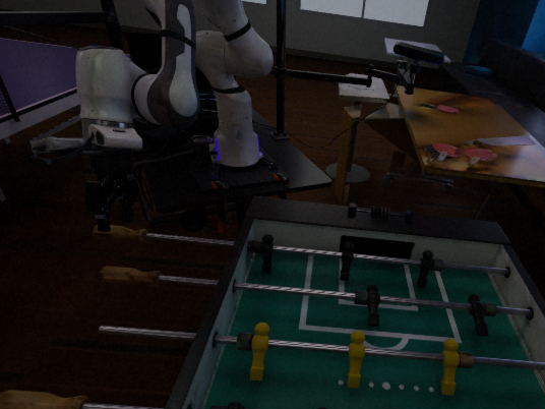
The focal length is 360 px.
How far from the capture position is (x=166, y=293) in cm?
192.5

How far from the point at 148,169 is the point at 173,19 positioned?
676 mm

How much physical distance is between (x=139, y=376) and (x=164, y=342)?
0.595 ft

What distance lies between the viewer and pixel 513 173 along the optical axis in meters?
1.533

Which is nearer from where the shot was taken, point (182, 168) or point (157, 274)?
point (157, 274)

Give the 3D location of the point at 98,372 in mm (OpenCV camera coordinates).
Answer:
(-689, 705, 1531)

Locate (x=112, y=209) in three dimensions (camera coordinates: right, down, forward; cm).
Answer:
(-100.5, 7.7, 263.3)

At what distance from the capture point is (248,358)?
28.47 inches

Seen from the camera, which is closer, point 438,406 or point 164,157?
point 438,406

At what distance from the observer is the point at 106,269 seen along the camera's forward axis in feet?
2.756

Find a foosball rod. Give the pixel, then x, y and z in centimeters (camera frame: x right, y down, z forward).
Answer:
(425,260), at (39.7, 15.0, 85.5)

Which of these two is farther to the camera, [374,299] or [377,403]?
[374,299]

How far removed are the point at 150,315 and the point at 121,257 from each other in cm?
51.4

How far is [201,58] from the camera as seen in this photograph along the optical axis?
120.8cm

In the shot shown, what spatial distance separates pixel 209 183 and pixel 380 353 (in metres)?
0.829

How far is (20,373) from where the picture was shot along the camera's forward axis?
1.548 metres

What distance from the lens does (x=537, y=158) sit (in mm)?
1707

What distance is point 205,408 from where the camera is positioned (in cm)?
63.4
